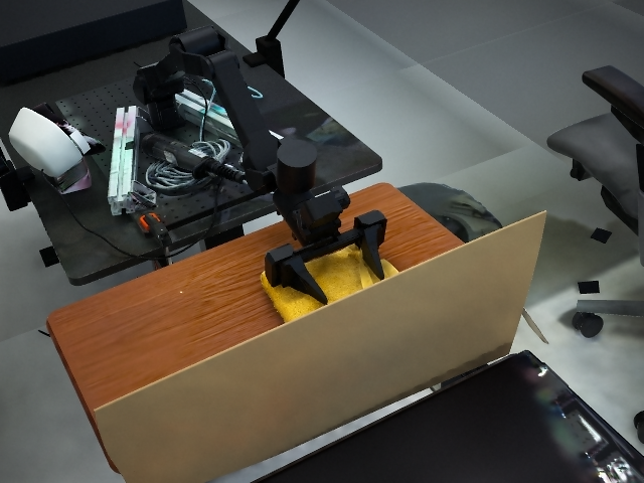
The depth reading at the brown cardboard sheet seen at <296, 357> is one hundred two centimetres.
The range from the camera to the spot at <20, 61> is two hundred two centimetres.
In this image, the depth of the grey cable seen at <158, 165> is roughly one hundred sixty-one centimetres.
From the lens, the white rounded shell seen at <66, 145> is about one hundred fifty centimetres away.
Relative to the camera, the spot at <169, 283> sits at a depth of one hundred thirty centimetres.
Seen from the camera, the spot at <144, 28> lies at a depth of two hundred twelve centimetres.
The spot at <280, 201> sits one hundred twenty-eight centimetres from the camera.
